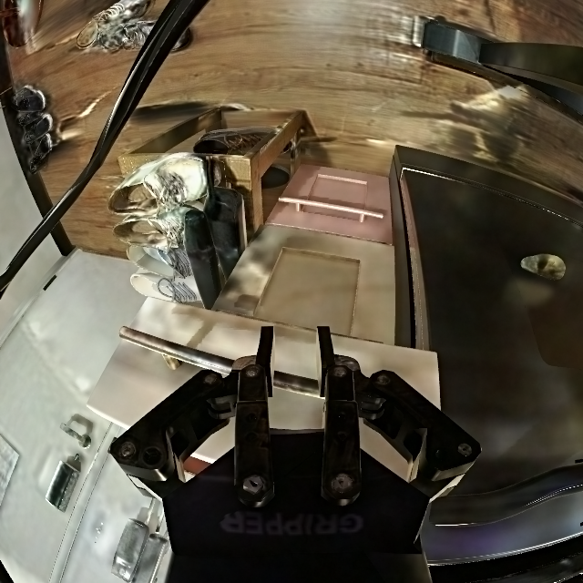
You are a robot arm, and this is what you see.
[request] Measure the straight-line distance from the grey sneaker at 127,41 to the pink drawer at 362,210. (Unit: cm)
[reply] 84.7
[request] The pink drawer at 362,210 is how far from the camera in cm?
[reply] 51.0
[request] Tell me how far into the scene the pale shoe at 156,191 sits, measured from the camera. (Unit: cm)
[reply] 40.3
[request] In this picture, how far from the camera is the spot at pixel 106,197 in cm?
[reply] 110.7
[request] Looking at this photo, is the spot at pixel 387,190 or the spot at pixel 278,143 farther from where the picture was taken?
[reply] spot at pixel 387,190
[request] What's the range from the camera to the grey sneaker at 127,41 in cm?
[reply] 51.4
[request] Quick check: how far is the spot at pixel 106,197 from the pale shoe at 156,191 in cm?
[reply] 100.6
